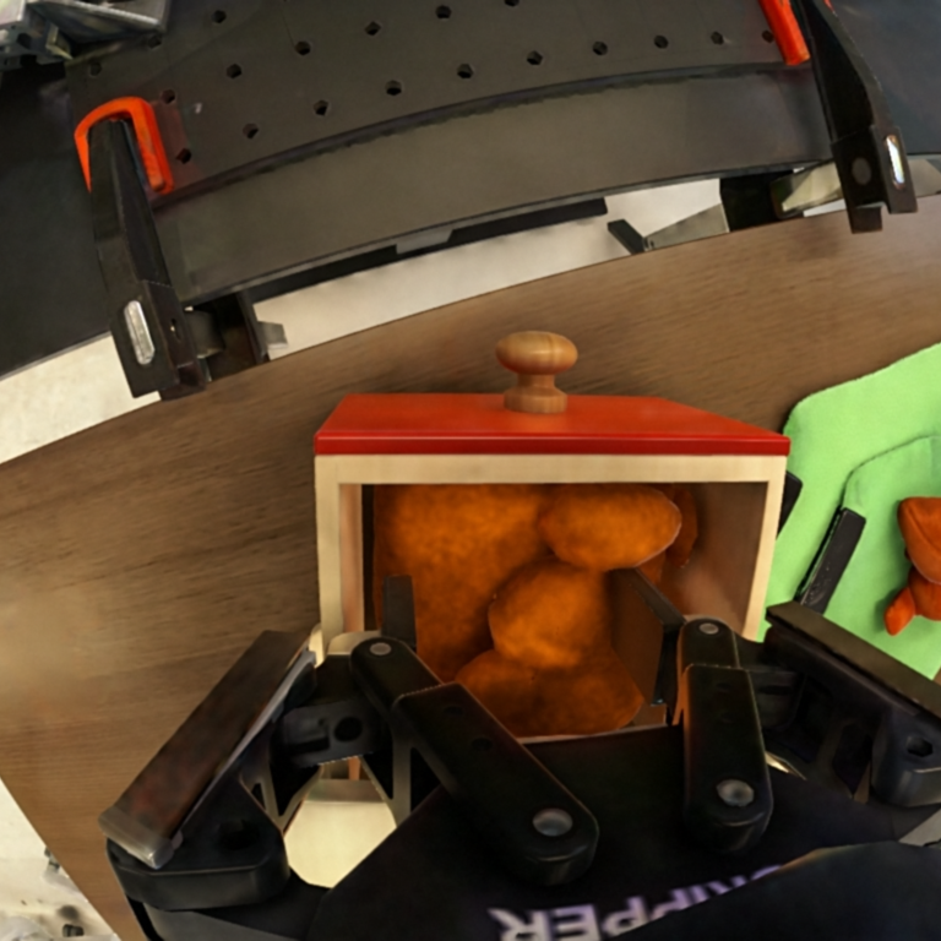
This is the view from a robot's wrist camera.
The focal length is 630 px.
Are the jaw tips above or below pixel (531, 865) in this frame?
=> Above
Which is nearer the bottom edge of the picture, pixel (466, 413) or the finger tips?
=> The finger tips
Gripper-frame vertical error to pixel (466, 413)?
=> 5 cm up
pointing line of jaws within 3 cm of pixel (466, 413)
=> Nope
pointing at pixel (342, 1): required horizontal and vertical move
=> 5 cm to the left; 19 cm up
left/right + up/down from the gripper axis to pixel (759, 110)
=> 11 cm to the right; 17 cm up
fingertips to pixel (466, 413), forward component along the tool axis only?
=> About 1 cm
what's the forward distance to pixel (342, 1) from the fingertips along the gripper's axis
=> About 6 cm
